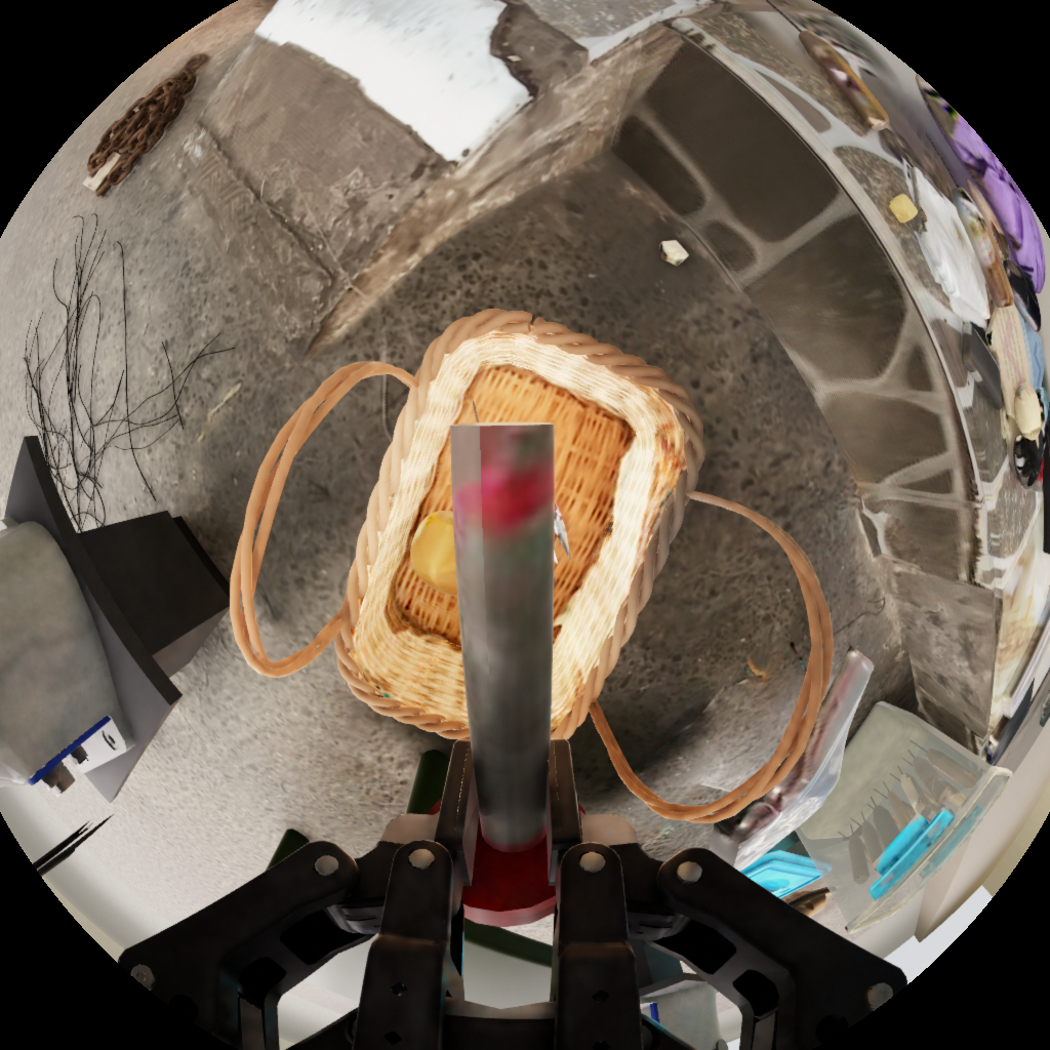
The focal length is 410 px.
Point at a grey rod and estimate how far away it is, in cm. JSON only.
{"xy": [519, 628], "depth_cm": 7.6}
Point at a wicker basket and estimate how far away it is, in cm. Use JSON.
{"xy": [644, 431], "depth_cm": 26.3}
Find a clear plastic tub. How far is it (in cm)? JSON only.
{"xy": [894, 789], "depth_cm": 27.5}
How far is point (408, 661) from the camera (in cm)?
26.8
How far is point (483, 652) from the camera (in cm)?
7.8
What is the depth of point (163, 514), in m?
0.28
